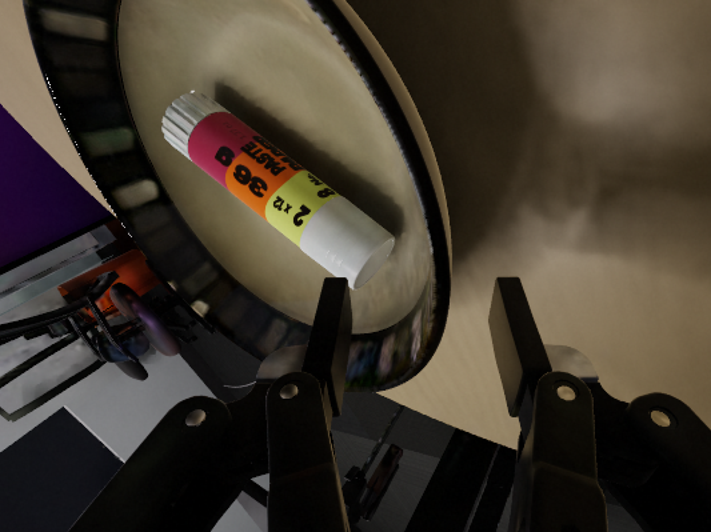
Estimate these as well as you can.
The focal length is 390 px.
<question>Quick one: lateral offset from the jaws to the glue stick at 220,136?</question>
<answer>My estimate is 0.084 meters left.</answer>
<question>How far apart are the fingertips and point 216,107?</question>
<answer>Something like 0.129 meters.</answer>
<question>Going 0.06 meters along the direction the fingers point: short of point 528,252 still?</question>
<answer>Nope</answer>
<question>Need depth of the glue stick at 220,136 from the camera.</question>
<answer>The camera is 0.168 meters from the glue stick at 220,136.</answer>
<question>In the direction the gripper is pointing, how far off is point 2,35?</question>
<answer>It's 0.237 meters.</answer>
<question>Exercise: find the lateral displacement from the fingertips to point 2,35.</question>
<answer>Roughly 0.305 meters left.</answer>
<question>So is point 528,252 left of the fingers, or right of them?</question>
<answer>Right for point 528,252.</answer>
